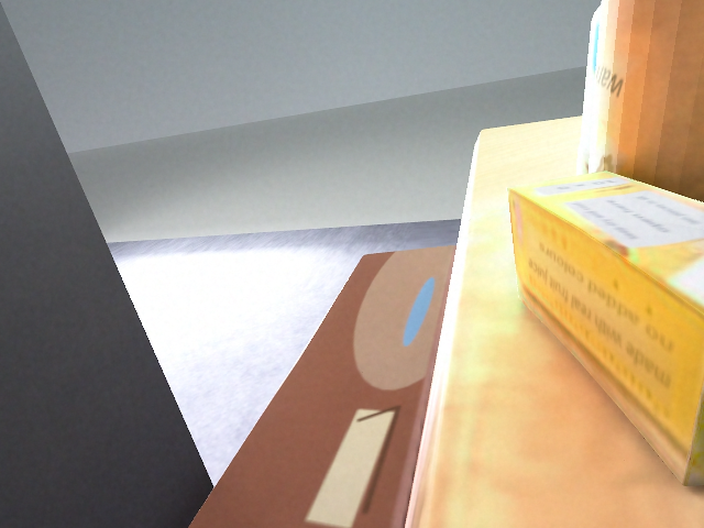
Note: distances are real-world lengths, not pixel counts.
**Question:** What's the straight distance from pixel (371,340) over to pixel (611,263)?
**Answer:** approximately 17.5 cm

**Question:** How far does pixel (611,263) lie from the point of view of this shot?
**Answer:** approximately 15.8 cm

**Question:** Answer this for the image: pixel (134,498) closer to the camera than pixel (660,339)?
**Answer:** no

